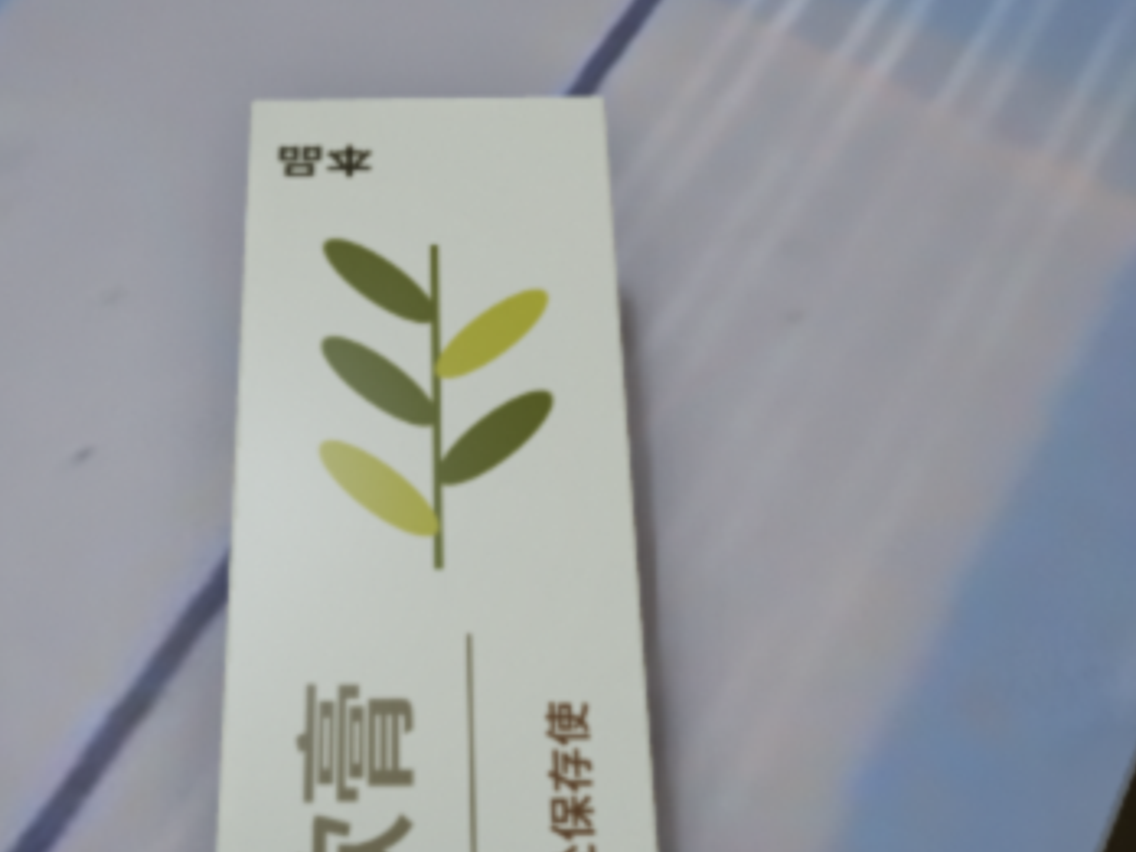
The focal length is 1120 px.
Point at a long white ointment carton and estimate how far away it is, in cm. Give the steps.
Pixel: (471, 582)
Edges: (221, 749), (649, 749)
Size in pixels = 649 − 221 = 428 px
True size ≈ 3.7 cm
Depth = focal length × true size ÷ size in pixels = 1120 × 3.7 ÷ 428 = 9.7 cm
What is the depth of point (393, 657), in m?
0.10
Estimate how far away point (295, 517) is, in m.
0.10
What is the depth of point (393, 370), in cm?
10.7
